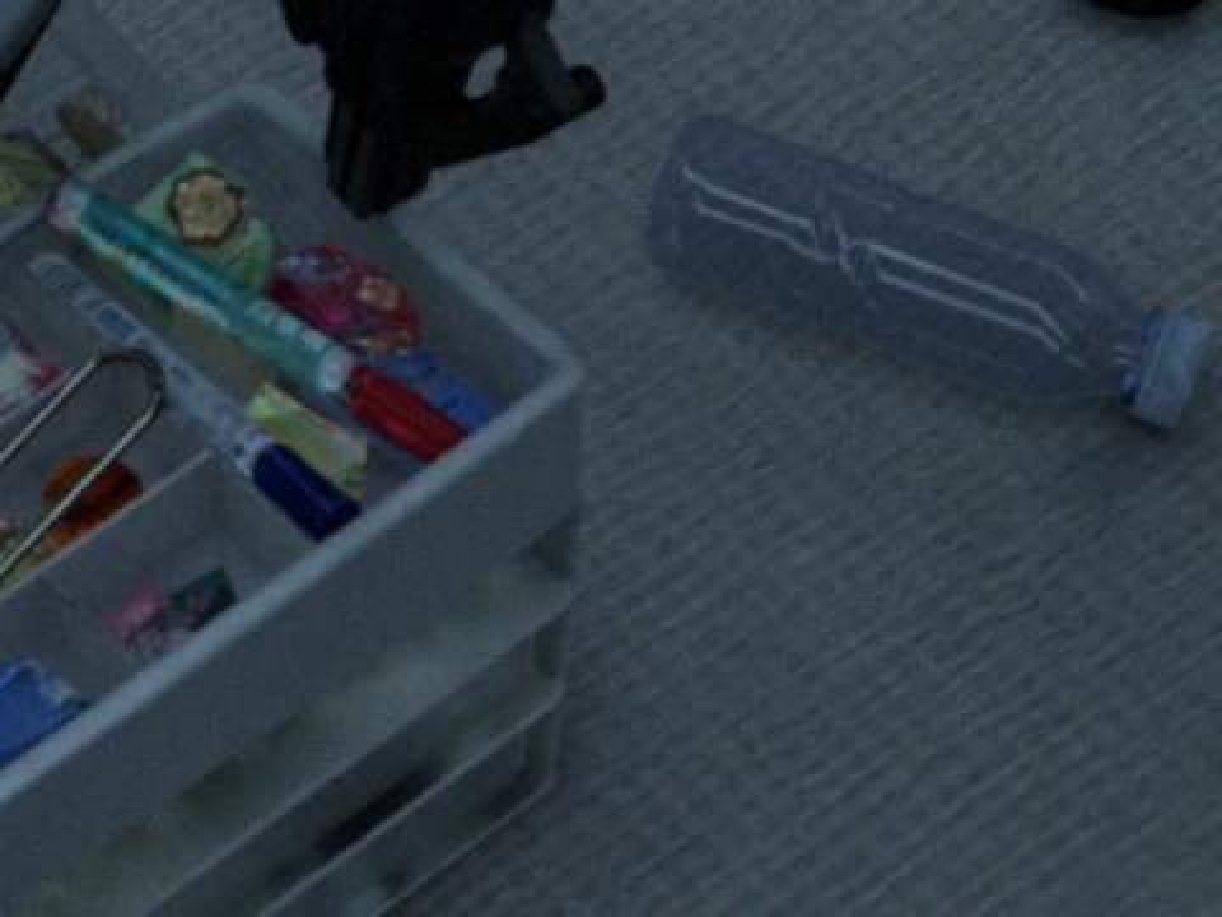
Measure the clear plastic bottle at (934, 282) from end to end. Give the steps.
Actual size ≈ 16.5 cm
Opposite edges: (657, 180), (1148, 361)
Size in the image = √((1148 - 657)² + (361 - 180)²) = 523 px
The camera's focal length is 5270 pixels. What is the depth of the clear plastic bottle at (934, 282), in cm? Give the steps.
Depth = focal length × actual size / size in the image = 5270 × 16.5 / 523 = 166.3 cm
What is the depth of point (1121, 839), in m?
1.622
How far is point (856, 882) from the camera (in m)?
1.612
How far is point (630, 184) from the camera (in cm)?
173.5
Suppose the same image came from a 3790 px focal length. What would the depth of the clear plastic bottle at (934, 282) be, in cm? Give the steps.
Depth = focal length × actual size / size in the image = 3790 × 16.5 / 523 = 119.6 cm
